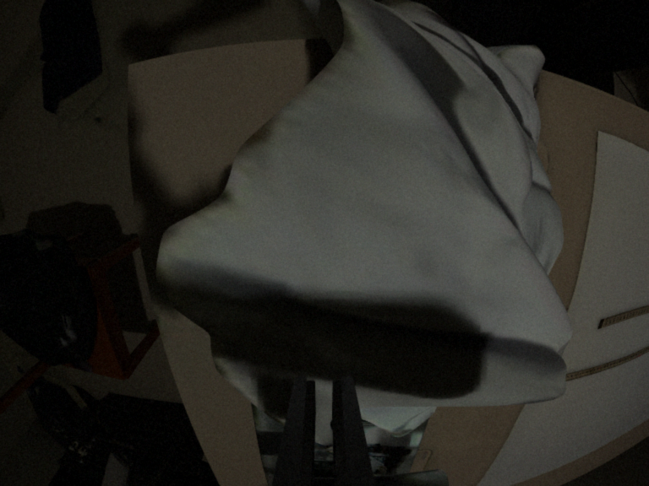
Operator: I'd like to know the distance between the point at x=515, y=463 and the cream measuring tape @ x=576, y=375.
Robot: 23.4 cm
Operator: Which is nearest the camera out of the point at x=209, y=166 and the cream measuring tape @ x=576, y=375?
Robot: the point at x=209, y=166
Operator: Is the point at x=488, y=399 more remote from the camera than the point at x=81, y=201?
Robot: nope
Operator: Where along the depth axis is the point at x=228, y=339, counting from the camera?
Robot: 14.5 cm
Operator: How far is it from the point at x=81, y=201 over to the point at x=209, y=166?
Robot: 126.5 cm
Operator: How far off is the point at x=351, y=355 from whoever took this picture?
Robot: 12.5 cm
